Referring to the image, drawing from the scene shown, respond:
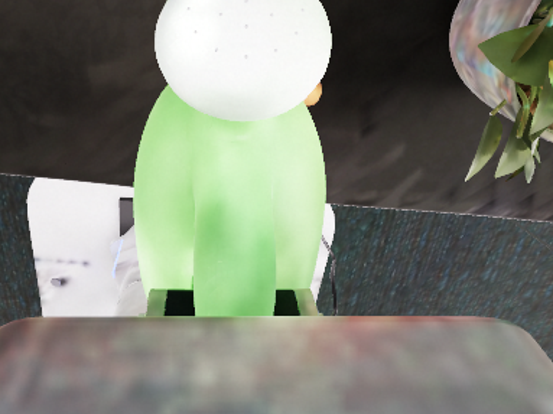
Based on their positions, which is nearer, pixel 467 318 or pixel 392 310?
pixel 467 318

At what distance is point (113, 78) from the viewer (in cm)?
37.0

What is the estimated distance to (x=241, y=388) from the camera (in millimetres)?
53

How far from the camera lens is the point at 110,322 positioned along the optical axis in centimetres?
5.8

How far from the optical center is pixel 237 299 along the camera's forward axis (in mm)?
91

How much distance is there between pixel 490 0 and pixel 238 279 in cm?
29.6

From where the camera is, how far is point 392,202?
47.4 cm

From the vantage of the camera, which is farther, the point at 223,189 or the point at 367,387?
the point at 223,189

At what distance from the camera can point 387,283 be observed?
128.2 cm

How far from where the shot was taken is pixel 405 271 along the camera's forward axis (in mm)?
1267

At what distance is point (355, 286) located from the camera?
1276 mm

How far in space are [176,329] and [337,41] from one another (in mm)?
369

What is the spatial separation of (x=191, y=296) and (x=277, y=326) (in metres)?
0.06

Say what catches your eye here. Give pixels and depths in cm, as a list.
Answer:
- light green lobed container (263, 157): 11.3 cm

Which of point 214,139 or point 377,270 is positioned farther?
point 377,270

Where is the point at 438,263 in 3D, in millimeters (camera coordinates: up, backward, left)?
(-157, -1263, -438)

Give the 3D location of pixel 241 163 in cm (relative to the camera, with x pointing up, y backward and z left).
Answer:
(1.1, -10.7, 0.9)

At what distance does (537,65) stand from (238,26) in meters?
0.23
